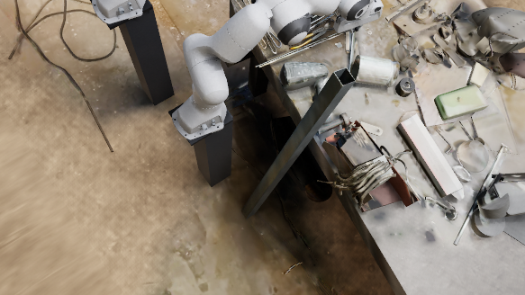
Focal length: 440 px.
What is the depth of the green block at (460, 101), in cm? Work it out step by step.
True size ≈ 21.2 cm
Edges: (437, 109), (483, 95)
Apparent size = √((483 - 437)² + (109 - 95)²) = 48 px
Distance from the camera = focal length · true size / apparent size = 440 · 21.2 / 48 = 194.3 cm
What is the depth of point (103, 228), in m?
2.494
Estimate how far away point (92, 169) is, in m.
2.562
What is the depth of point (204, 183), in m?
2.619
